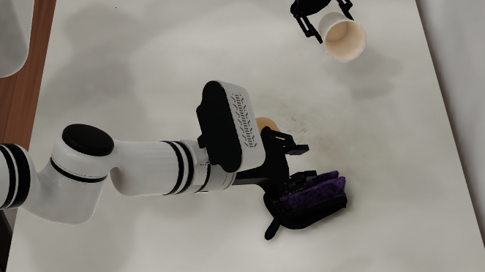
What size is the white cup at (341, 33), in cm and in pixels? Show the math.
Actual size ≈ 6.9 cm
Edge pixels: (330, 58), (349, 19)
Size in the image = √((349 - 330)² + (58 - 19)²) = 43 px
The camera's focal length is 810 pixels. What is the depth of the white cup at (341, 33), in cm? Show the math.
Depth = focal length × actual size / size in the image = 810 × 6.9 / 43 = 130.0 cm
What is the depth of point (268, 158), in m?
0.972
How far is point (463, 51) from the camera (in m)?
1.310
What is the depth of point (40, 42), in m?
2.627
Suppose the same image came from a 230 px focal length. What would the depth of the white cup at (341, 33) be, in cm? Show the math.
Depth = focal length × actual size / size in the image = 230 × 6.9 / 43 = 36.9 cm
